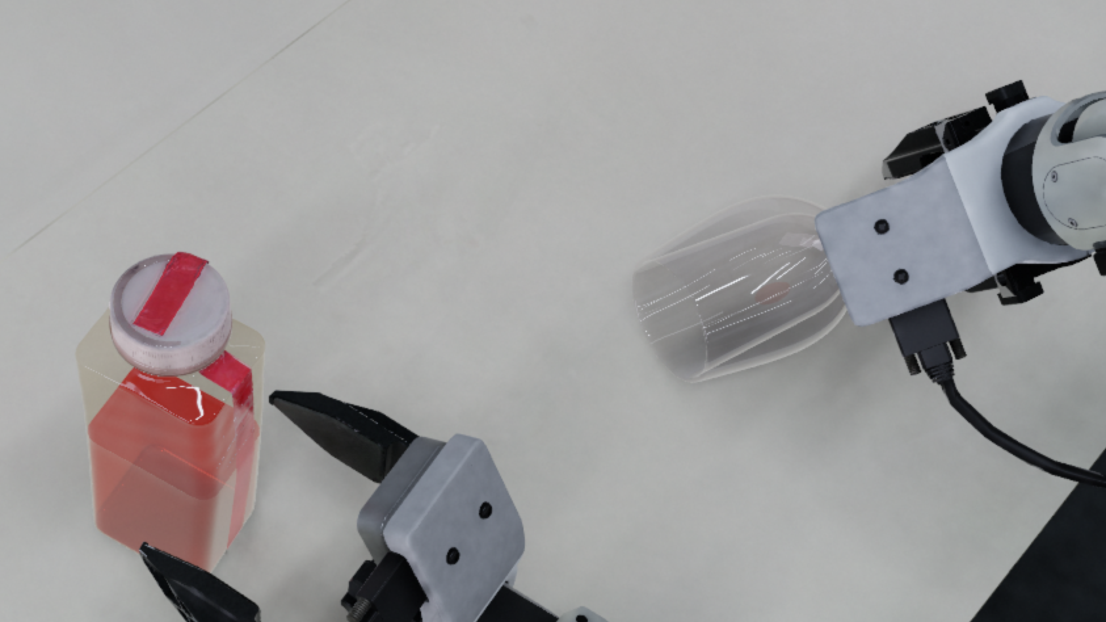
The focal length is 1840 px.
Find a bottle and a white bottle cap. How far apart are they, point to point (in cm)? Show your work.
Bottle: pixel (159, 427), depth ≈ 61.7 cm
White bottle cap: pixel (190, 282), depth ≈ 59.9 cm
Difference in the image plane ≈ 5.1 cm
Depth difference = 61.7 − 59.9 = 1.8 cm
Straight-line distance = √(difference in the image plane² + depth difference²) = √(5.1² + 1.8²) = 5.4 cm
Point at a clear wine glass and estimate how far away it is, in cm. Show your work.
Location: (740, 289)
Edge pixels: (715, 212), (765, 363)
Size in pixels = √((765 − 715)² + (363 − 212)²) = 159 px
Actual size ≈ 6.6 cm
Depth = focal length × actual size / size in pixels = 1840 × 6.6 / 159 = 76.4 cm
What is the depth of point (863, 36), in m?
0.919
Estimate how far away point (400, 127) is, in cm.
84.8
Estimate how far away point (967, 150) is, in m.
0.685
